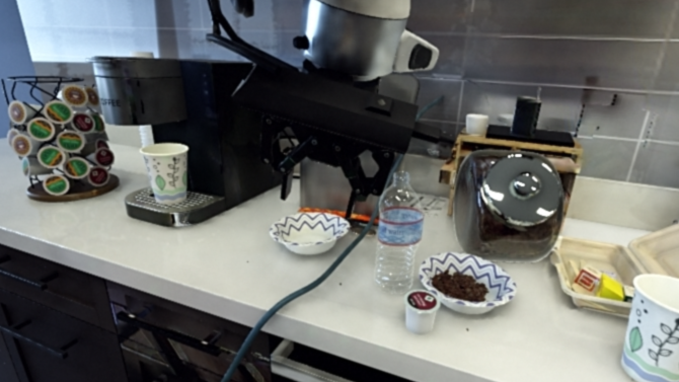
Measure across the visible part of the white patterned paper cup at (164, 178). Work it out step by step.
Real size ≈ 13.4 cm
Opposite edges: (164, 143), (164, 204)
Size in pixels = 204 − 143 = 61 px
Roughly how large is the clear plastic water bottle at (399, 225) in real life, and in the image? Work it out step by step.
Real size ≈ 18.8 cm
Opposite edges: (395, 292), (404, 171)
Size in pixels = √((404 − 395)² + (292 − 171)²) = 121 px
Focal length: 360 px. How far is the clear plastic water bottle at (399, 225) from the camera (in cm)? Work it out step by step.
Depth = focal length × real size / size in pixels = 360 × 18.8 / 121 = 55.9 cm
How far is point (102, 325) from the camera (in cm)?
74.5
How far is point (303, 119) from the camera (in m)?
0.261
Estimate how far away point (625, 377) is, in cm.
43.6
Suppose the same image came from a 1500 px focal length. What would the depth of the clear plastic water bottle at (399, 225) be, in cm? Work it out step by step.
Depth = focal length × real size / size in pixels = 1500 × 18.8 / 121 = 233.1 cm
